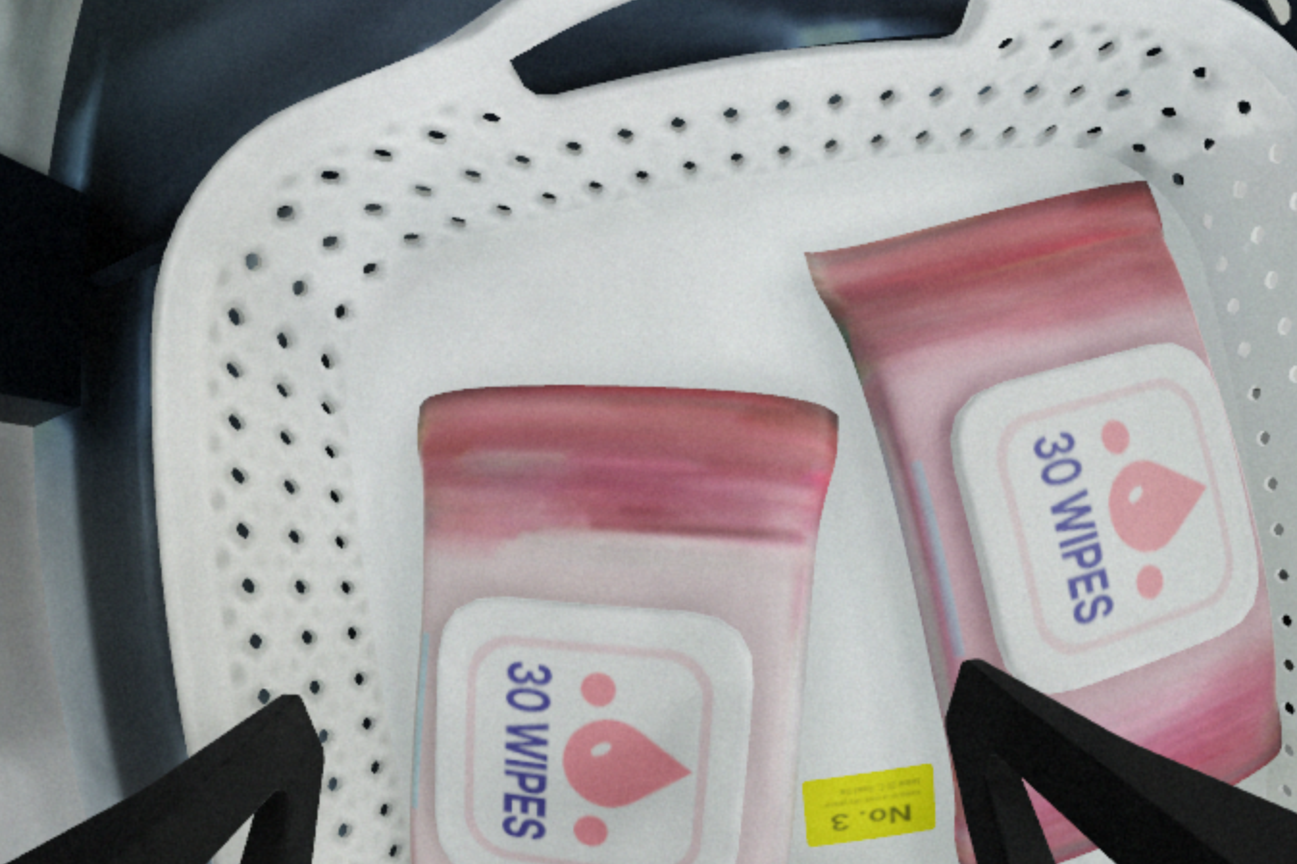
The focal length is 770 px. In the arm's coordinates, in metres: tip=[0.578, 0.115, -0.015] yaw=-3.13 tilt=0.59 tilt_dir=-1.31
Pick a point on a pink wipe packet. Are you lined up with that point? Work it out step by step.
Pink wipe packet: pixel (655, 770)
Going straight down, the gripper lands at: (668, 666)
Gap right in the picture ≈ -0.004 m
Gap up in the picture ≈ -0.022 m
Picture right, in the arm's axes = (cos(yaw), sin(yaw)) = (cos(-3.13), sin(-3.13)) = (-1.000, -0.012)
Picture up, in the arm's axes = (-sin(yaw), cos(yaw)) = (0.012, -1.000)
Move = gap right · picture right + gap up · picture up = -0.004 · (-1.000, -0.012) + (-0.022) · (0.012, -1.000) = (0.004, 0.022) m
Target = tip + move = (0.578, 0.115) + (0.004, 0.022) = (0.582, 0.137) m
Length of the move = √(0.004² + 0.022²) = 0.022 m
Lined up (within 0.02 m)? 0.022 ≥ 0.02, so no
